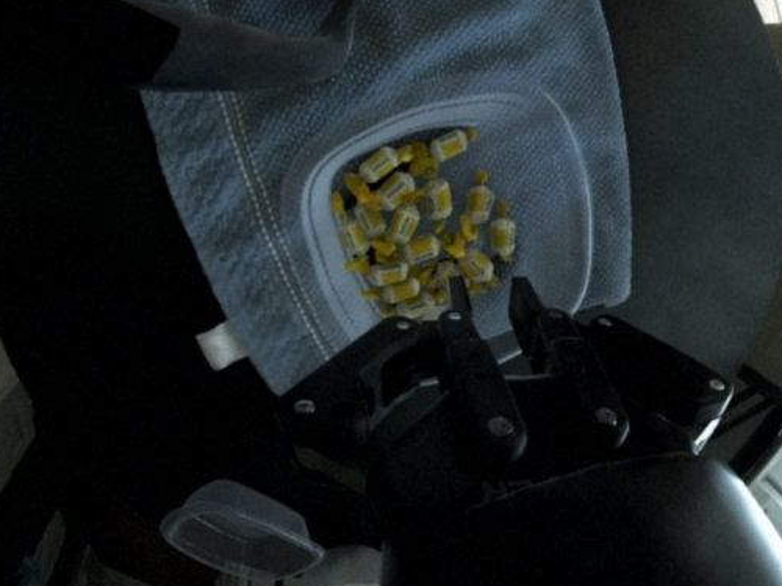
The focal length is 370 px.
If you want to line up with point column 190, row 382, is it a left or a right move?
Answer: Looks like left.
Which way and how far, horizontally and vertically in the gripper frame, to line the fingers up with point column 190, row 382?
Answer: It's 23.7 centimeters left and 11.8 centimeters down.
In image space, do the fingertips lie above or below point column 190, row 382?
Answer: The fingertips appear above point column 190, row 382 in the image.
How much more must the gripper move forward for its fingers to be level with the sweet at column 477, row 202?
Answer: The sweet at column 477, row 202: 7.8 centimeters.
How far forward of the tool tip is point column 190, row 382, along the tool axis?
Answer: 5.8 centimeters forward.
